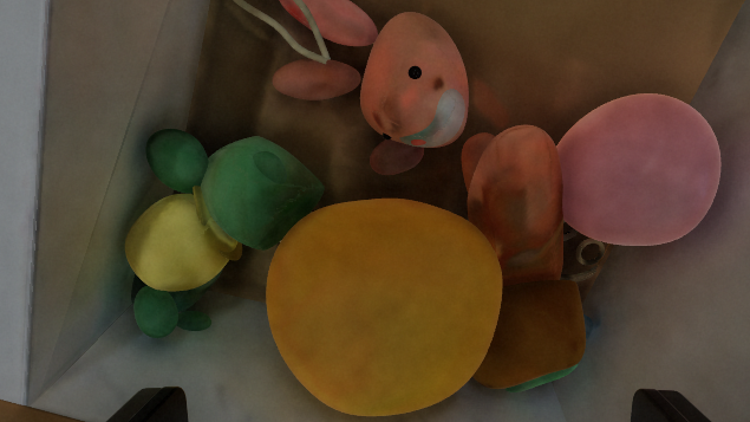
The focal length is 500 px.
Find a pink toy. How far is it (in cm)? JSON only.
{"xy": [636, 169], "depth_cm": 12.5}
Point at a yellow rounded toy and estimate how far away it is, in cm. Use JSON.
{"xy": [333, 287], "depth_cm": 11.5}
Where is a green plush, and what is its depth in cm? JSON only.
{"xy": [250, 187], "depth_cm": 12.3}
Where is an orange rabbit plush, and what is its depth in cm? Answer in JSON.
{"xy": [416, 46], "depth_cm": 12.1}
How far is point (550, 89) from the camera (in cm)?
16.1
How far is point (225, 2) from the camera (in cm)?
13.8
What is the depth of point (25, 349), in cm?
10.5
